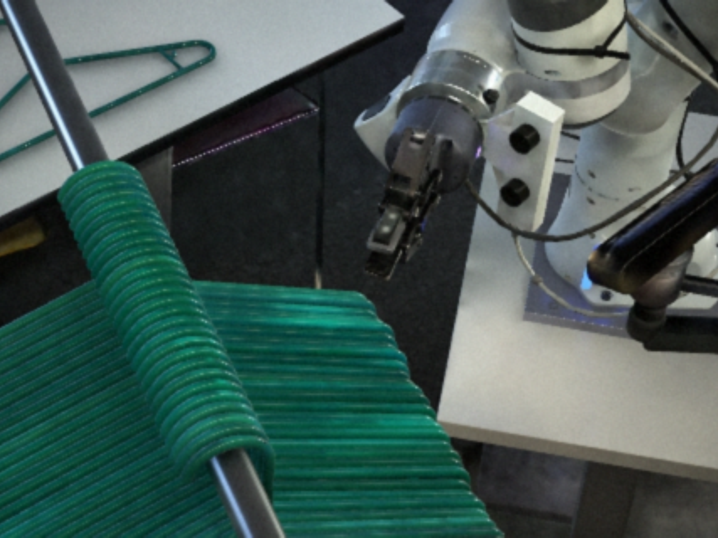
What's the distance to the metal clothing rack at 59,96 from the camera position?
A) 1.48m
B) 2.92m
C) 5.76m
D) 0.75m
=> A)
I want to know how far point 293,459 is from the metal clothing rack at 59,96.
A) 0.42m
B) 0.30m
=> B)
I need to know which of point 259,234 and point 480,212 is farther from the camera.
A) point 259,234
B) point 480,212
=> A)
